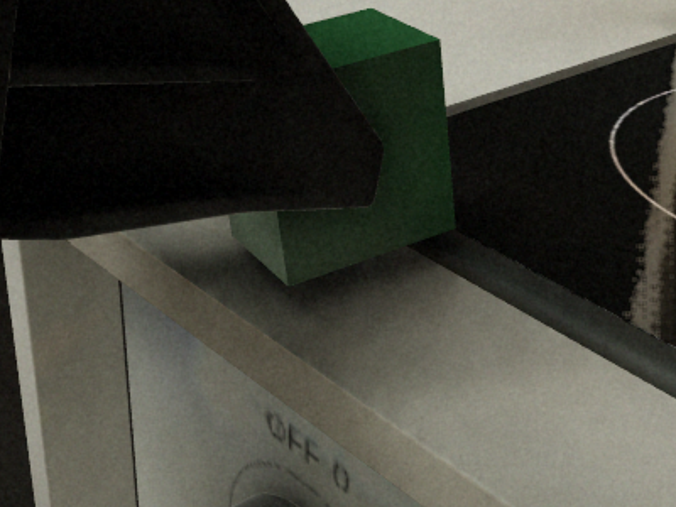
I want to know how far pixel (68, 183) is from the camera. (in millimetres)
199 millimetres.
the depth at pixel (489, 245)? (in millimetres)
251 millimetres.
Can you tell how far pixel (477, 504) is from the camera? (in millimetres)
194 millimetres.
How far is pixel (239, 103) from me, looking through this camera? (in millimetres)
209 millimetres.
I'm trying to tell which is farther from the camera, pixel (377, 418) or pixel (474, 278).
Pixel (474, 278).
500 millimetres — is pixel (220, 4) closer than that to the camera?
Yes.
